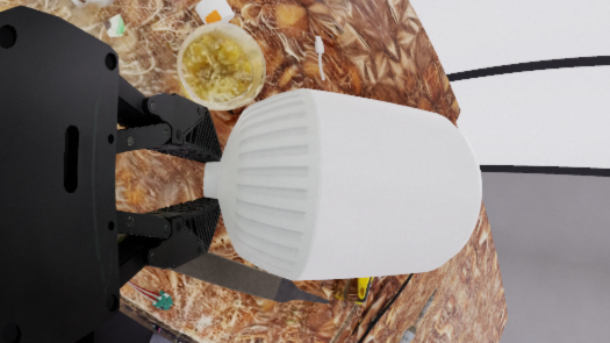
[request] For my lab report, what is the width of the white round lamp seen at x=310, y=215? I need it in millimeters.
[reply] roughly 108 millimeters
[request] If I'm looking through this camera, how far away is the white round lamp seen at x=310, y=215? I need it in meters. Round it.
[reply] It's about 0.14 meters away.
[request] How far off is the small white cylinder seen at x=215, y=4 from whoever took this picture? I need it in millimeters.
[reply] Depth: 194 millimeters.
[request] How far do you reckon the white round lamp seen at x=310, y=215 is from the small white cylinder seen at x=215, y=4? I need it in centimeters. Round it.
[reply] Close to 19 centimeters.
